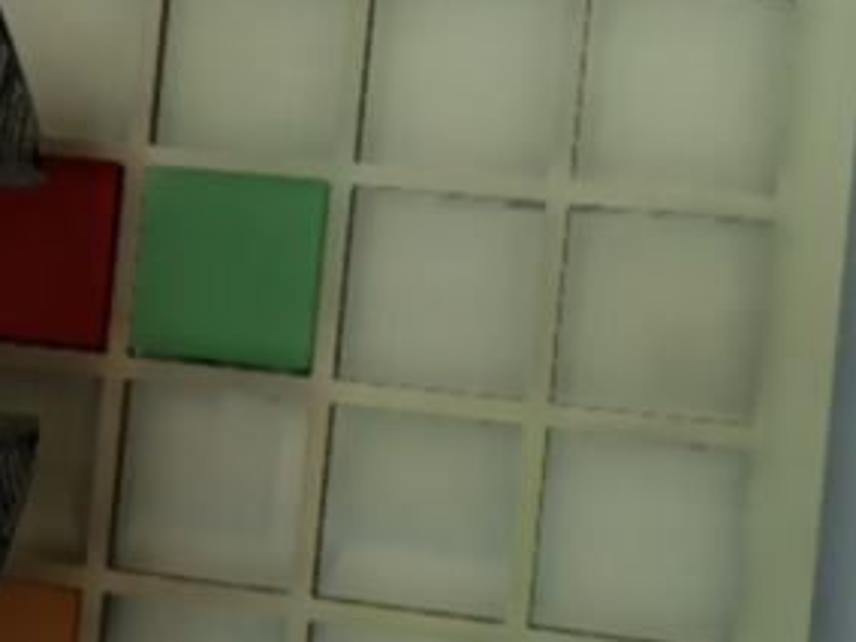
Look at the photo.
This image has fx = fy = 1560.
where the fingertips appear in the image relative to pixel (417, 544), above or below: Above
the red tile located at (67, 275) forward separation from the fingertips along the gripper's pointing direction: 1 cm
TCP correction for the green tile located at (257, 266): Right by 3 cm, up by 0 cm
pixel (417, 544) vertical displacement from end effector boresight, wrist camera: Down by 3 cm
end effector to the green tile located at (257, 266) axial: 1 cm
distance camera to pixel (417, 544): 21 cm
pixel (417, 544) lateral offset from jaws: Right by 5 cm
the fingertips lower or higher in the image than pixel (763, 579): Higher
